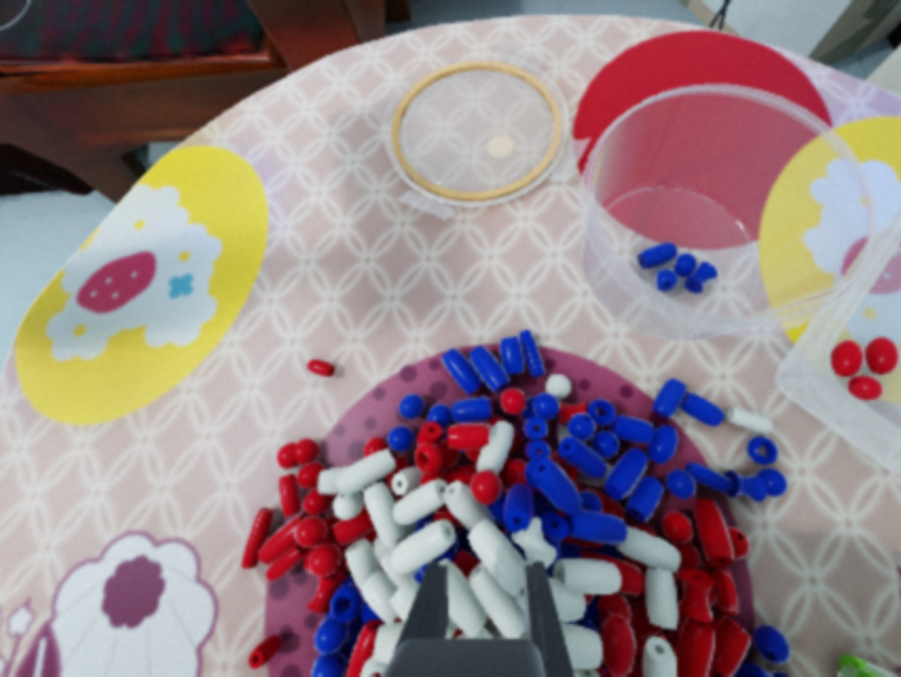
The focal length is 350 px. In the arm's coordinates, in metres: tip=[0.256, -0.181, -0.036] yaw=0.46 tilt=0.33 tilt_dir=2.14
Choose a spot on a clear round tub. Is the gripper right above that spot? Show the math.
Clear round tub: at (787, 267)
Spot straight below the gripper: (491, 563)
Error right in the image ≈ 0.191 m
Error up in the image ≈ 0.161 m
Image right, in the arm's axes = (cos(yaw), sin(yaw)) = (cos(0.46), sin(0.46)) = (0.896, 0.444)
Image up, in the arm's axes = (-sin(yaw), cos(yaw)) = (-0.444, 0.896)
Move = error right × image right + error up × image up = 0.191 × (0.896, 0.444) + 0.161 × (-0.444, 0.896) = (0.100, 0.229) m
Goal = tip + move = (0.256, -0.181) + (0.100, 0.229) = (0.356, 0.048) m
Length of the move = √(0.100² + 0.229²) = 0.250 m
Lined up (within 0.02 m)? 0.250 ≥ 0.02, so no
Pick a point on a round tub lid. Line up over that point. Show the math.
Round tub lid: at (468, 123)
Spot straight below the gripper: (491, 563)
Error right in the image ≈ -0.025 m
Error up in the image ≈ 0.310 m
Image right, in the arm's axes = (cos(yaw), sin(yaw)) = (cos(0.46), sin(0.46)) = (0.896, 0.444)
Image up, in the arm's axes = (-sin(yaw), cos(yaw)) = (-0.444, 0.896)
Move = error right × image right + error up × image up = -0.025 × (0.896, 0.444) + 0.310 × (-0.444, 0.896) = (-0.160, 0.267) m
Goal = tip + move = (0.256, -0.181) + (-0.160, 0.267) = (0.096, 0.086) m
Length of the move = √((-0.160)² + 0.267²) = 0.311 m
Lined up to begin with (within 0.02 m)? 0.311 ≥ 0.02, so no
